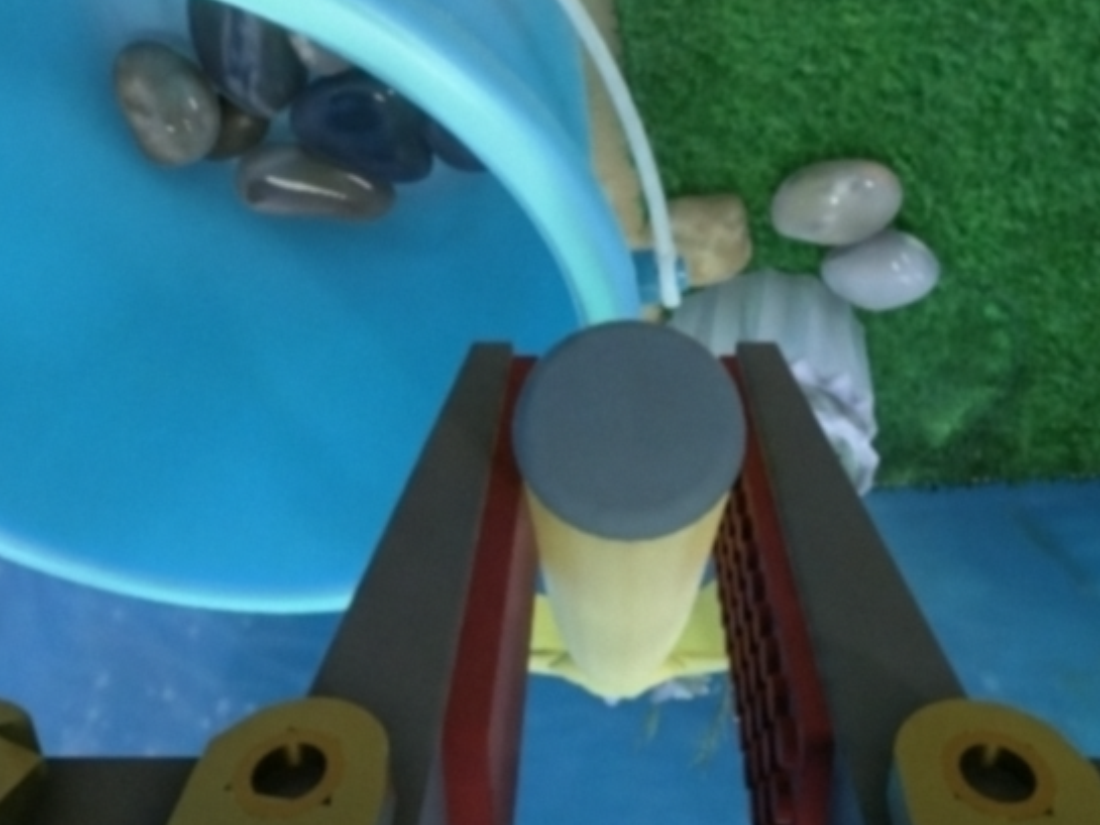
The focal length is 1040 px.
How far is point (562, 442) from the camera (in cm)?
8.7
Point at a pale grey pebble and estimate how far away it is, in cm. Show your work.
Position in the image: (862, 186)
Edges: (773, 201), (900, 201)
Span in pixels = 900 - 773 = 127 px
Actual span: about 4.8 cm
Depth = focal length * actual span / span in pixels = 1040 * 4.8 / 127 = 39.3 cm
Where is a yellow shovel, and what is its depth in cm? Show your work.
Position in the image: (586, 448)
Edges: (530, 507), (724, 507)
Span in pixels = 724 - 530 = 194 px
Actual span: about 1.7 cm
Depth = focal length * actual span / span in pixels = 1040 * 1.7 / 194 = 9.1 cm
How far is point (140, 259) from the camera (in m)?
0.360
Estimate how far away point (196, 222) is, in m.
0.383
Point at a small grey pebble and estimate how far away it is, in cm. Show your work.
Position in the image: (168, 81)
Edges: (140, 38), (194, 161)
Span in pixels = sqrt((194 - 140)^2 + (161 - 38)^2) = 134 px
Actual span: about 4.5 cm
Depth = focal length * actual span / span in pixels = 1040 * 4.5 / 134 = 34.9 cm
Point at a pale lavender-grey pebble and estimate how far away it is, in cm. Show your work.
Position in the image: (870, 277)
Edges: (831, 288), (931, 252)
Span in pixels = sqrt((931 - 831)^2 + (288 - 252)^2) = 106 px
Actual span: about 4.2 cm
Depth = focal length * actual span / span in pixels = 1040 * 4.2 / 106 = 41.2 cm
